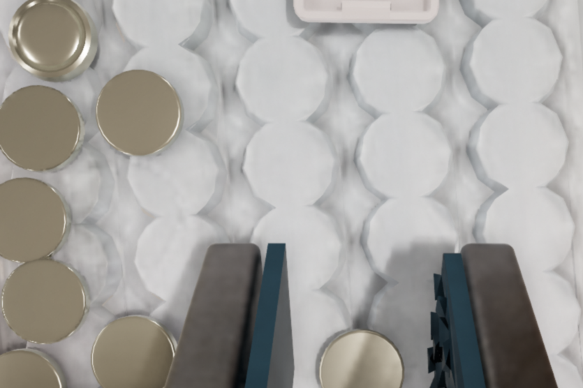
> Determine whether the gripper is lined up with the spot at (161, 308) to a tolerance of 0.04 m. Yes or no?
yes
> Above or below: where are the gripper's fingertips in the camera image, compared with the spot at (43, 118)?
below
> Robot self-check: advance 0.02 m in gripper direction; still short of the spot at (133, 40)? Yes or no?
yes
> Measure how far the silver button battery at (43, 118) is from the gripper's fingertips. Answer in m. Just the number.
0.049
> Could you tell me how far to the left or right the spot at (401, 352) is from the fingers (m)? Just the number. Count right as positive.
0.006
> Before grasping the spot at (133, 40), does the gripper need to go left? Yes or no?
yes
